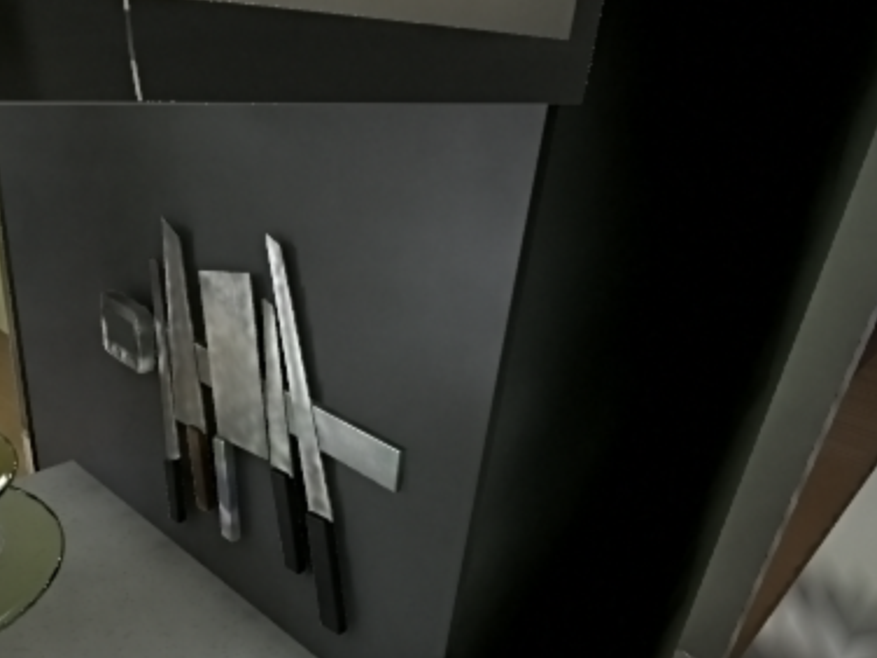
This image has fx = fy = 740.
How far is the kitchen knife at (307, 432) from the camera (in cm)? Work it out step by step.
Physical size ≈ 34.1 cm
Opposite edges: (281, 245), (335, 631)
Size in pixels = √((335 − 281)² + (631 − 245)²) = 390 px
Distance = focal length × physical size ÷ size in pixels = 740 × 34.1 ÷ 390 = 64.7 cm
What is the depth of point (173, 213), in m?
0.69
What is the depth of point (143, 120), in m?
0.68
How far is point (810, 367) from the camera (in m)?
1.55
